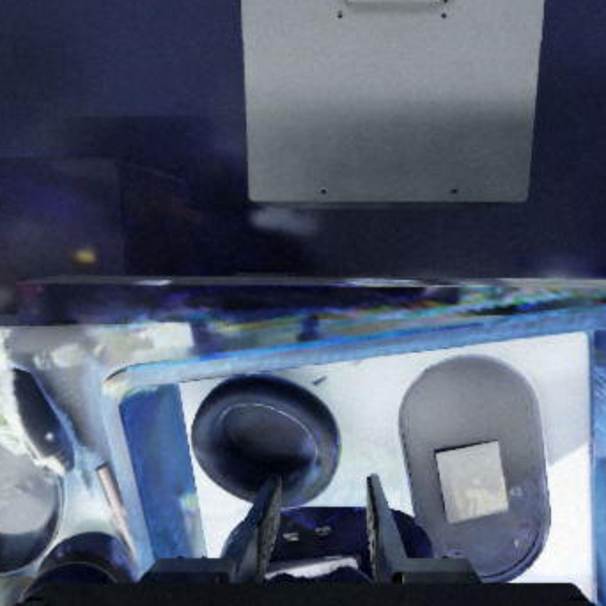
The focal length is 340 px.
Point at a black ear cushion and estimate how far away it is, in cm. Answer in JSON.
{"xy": [250, 438], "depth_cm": 24.1}
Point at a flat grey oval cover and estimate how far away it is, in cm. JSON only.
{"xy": [443, 422], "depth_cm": 24.2}
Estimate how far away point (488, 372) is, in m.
0.236
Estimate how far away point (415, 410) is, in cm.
24.0
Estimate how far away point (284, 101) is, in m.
0.632
